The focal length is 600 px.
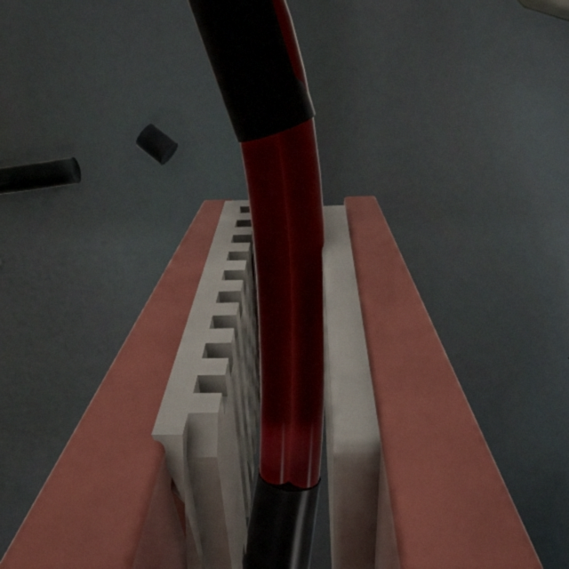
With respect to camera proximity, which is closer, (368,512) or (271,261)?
(368,512)

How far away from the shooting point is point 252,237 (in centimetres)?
6.4

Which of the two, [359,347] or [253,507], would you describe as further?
[253,507]

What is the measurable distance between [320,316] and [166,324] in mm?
21

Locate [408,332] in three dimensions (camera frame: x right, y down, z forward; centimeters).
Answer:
(1.0, 0.4, 4.7)

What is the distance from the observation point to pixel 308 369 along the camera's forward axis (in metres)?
0.067

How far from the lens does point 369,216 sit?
0.067 meters

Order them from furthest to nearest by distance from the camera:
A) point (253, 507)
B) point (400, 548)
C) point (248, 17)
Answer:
point (253, 507) → point (248, 17) → point (400, 548)

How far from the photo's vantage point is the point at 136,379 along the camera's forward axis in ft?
0.142

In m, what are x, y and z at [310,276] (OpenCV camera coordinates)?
(0.003, -0.001, 0.063)

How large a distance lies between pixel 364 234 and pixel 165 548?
37mm

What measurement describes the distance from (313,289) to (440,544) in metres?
0.036

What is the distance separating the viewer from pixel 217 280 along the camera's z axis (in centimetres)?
5.5

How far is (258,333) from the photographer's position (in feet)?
0.229

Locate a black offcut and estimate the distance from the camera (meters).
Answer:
(44, 174), 0.101 meters

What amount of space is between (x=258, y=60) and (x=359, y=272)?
2.2cm

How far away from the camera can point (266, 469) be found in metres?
0.072

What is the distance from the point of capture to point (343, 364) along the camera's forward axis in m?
0.045
